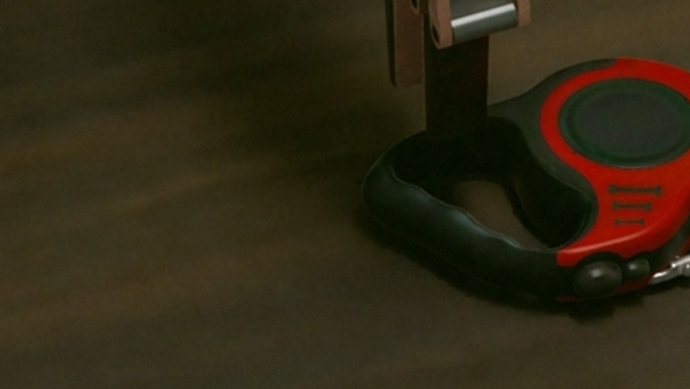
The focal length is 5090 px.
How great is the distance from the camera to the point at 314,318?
1.69 metres

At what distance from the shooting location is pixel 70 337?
5.514 ft

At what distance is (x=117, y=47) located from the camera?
1795mm

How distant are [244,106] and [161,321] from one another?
11.4cm

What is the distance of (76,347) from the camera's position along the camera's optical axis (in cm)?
167.7

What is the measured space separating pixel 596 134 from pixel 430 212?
0.214 ft

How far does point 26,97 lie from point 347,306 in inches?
6.14

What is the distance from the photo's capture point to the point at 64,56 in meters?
1.79

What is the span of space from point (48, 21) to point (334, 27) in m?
0.10

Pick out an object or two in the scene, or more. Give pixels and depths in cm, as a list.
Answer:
- red retractable leash housing (604,196): 169.1 cm

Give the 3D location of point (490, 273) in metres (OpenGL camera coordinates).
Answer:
(0.048, -0.026, -1.685)

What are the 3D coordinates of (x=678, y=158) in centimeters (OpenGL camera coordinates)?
(11.2, 1.2, -170.5)

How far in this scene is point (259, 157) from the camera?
1750 mm

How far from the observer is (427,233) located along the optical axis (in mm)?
1695

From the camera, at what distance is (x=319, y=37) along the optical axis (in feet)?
5.90
